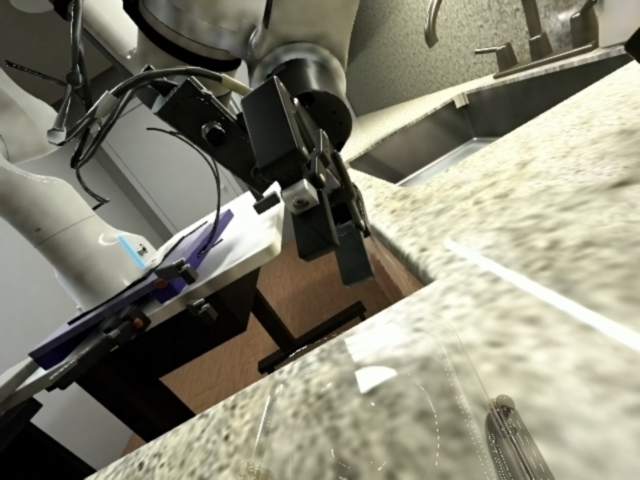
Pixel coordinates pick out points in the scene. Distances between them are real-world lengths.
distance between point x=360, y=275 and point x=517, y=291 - 9.5 cm
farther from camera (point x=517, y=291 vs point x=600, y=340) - point x=517, y=291
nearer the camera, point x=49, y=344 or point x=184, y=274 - point x=184, y=274
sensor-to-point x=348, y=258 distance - 21.1 cm
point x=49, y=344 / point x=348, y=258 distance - 62.3 cm
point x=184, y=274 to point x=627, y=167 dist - 50.1 cm
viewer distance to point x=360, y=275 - 20.1 cm
